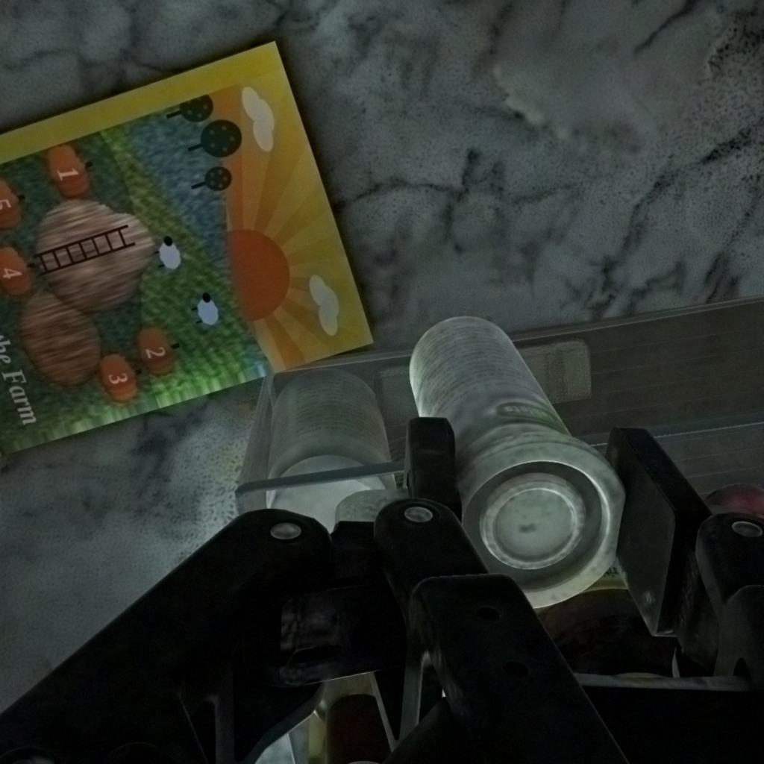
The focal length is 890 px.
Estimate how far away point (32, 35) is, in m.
0.35
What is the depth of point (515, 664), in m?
0.09
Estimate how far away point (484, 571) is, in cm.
10.9
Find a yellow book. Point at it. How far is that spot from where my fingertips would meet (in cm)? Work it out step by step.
Where the fingertips would meet: pixel (519, 465), depth ≈ 17.0 cm
Yellow book: pixel (125, 304), depth ≈ 38.5 cm
Forward = object depth - fingertip depth = 38.5 - 17.0 = 21.5 cm
Right of the fingertips ≈ -13.8 cm
Down from the fingertips ≈ -5.0 cm
Total distance = √(forward² + right² + down²) = √(21.5² + (-13.8)² + (-5.0)²) = 26.0 cm
